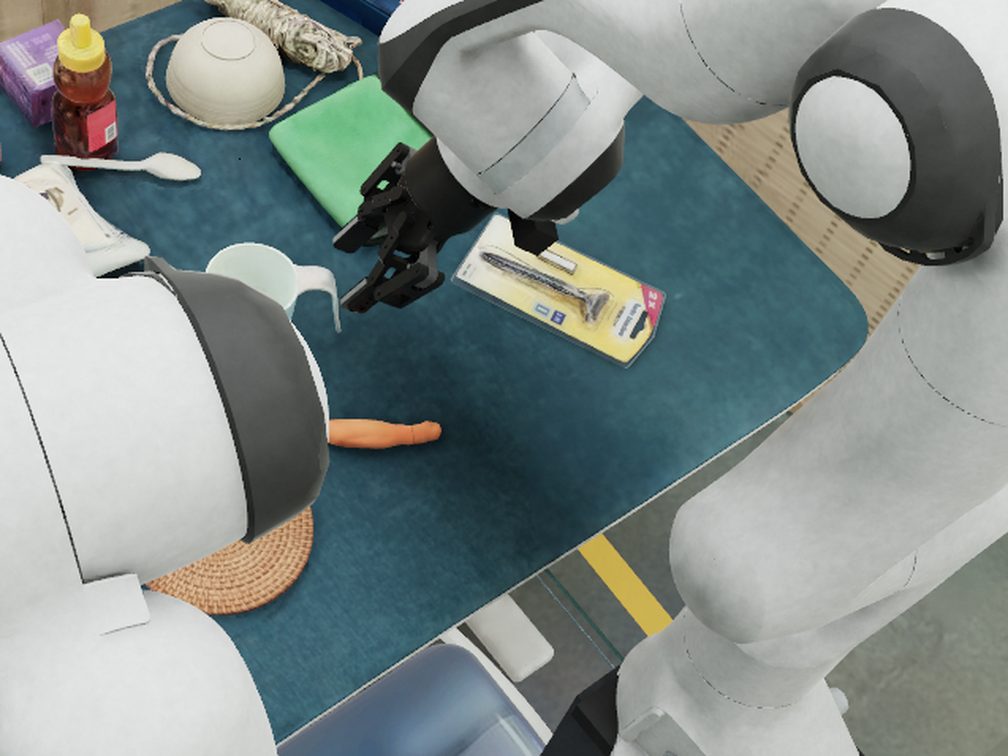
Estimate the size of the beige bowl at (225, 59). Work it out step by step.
Real span ≈ 11.3 cm
Opposite edges: (166, 71), (282, 71)
Span in the image = 282 - 166 = 116 px
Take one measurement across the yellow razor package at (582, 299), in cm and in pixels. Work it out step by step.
Real span ≈ 19.4 cm
Opposite edges: (471, 245), (654, 334)
Span in the image = √((654 - 471)² + (334 - 245)²) = 203 px
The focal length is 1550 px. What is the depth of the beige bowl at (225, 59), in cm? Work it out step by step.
Distance from the camera = focal length × real span / span in the image = 1550 × 11.3 / 116 = 151.0 cm
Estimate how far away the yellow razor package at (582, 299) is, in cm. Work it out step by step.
Distance from the camera = focal length × real span / span in the image = 1550 × 19.4 / 203 = 148.1 cm
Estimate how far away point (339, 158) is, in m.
1.473
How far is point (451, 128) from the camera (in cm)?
103.6
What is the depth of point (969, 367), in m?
0.767
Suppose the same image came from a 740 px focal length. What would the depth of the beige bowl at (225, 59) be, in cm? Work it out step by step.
Distance from the camera = focal length × real span / span in the image = 740 × 11.3 / 116 = 72.1 cm
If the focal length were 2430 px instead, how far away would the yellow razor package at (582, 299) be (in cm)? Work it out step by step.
Distance from the camera = focal length × real span / span in the image = 2430 × 19.4 / 203 = 232.2 cm
